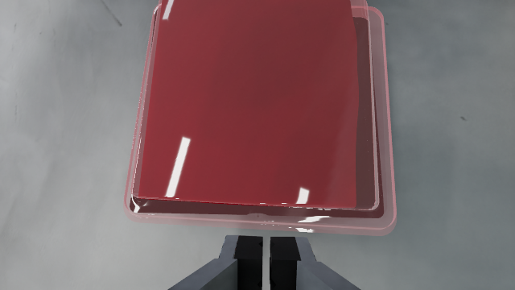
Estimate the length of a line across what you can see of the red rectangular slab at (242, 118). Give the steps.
Physical size: about 15.6 cm
Opposite edges: (136, 118), (390, 118)
Size in the image = 390 - 136 = 254 px
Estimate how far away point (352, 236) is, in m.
0.162
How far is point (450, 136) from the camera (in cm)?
17.4
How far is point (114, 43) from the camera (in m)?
0.196
